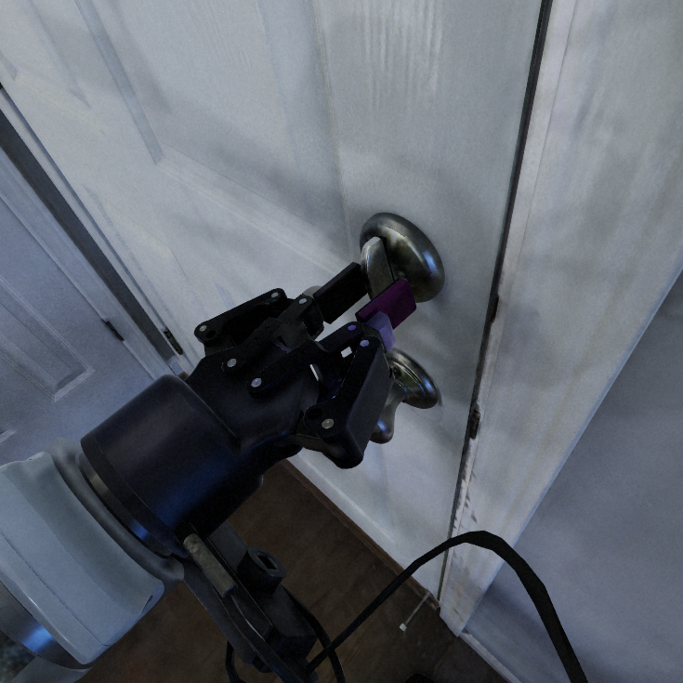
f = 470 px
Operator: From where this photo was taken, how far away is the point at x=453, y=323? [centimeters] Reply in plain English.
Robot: Looking through the camera, the point at x=453, y=323 is about 30.4 cm away.
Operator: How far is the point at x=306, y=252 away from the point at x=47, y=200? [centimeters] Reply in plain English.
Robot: A string stretched from the point at x=306, y=252 to the point at x=47, y=200 would measure 95.9 cm.
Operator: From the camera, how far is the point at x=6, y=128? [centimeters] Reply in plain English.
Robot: Looking through the camera, the point at x=6, y=128 is about 94.7 cm away.
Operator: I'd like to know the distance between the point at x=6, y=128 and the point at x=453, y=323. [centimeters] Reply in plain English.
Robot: As the crow flies, the point at x=6, y=128 to the point at x=453, y=323 is 106.8 cm.
